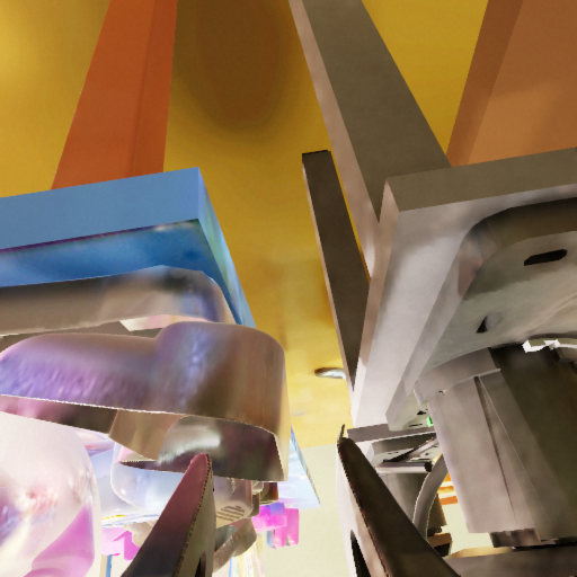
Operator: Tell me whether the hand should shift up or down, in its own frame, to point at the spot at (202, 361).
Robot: You'd move up.
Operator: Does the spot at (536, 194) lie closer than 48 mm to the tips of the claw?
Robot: No.
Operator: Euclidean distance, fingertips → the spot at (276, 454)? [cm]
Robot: 8.7 cm in a straight line.
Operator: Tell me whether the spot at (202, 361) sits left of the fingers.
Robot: Yes.
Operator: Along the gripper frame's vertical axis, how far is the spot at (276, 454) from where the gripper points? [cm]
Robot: Move 6.8 cm down.
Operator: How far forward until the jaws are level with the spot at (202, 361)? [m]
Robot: Estimated 0.009 m.
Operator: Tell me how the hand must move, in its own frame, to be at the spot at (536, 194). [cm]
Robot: Move the gripper 6.5 cm right, 6.2 cm up and 2.3 cm forward.
